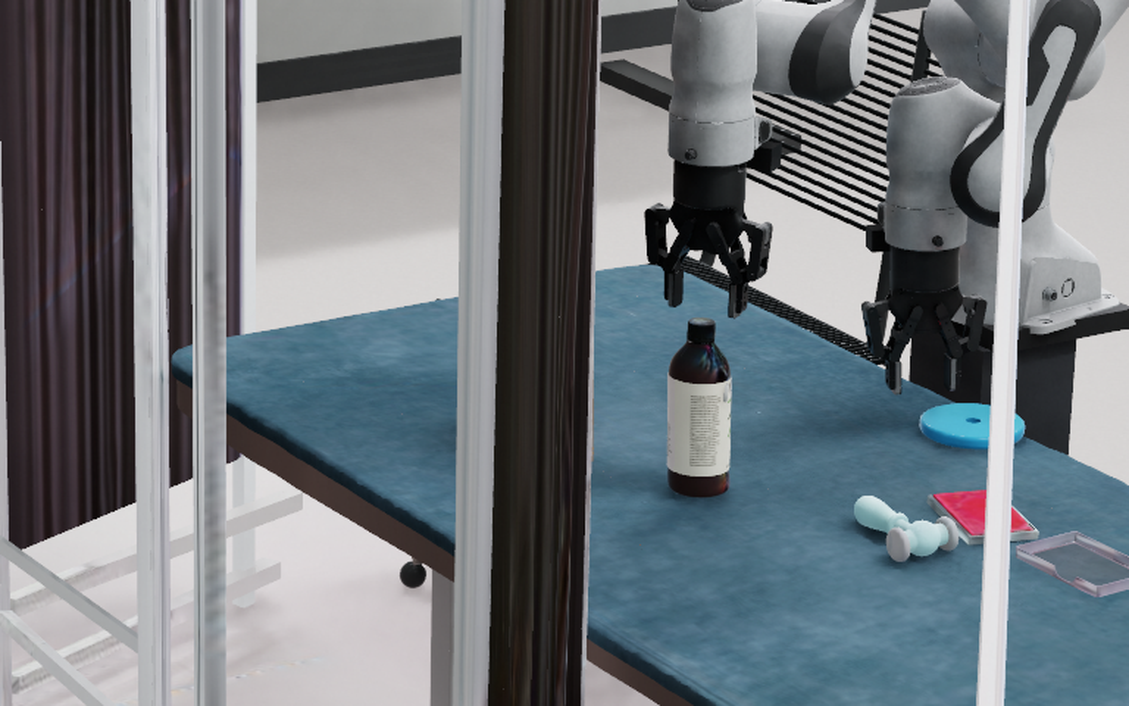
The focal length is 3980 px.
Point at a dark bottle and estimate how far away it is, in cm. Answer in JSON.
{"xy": [696, 471], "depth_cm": 417.8}
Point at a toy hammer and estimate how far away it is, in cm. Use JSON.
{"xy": [897, 524], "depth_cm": 407.9}
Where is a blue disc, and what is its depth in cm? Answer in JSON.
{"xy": [957, 430], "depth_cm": 436.7}
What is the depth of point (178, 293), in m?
5.390
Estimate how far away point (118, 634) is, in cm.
488.3
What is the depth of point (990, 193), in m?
4.153
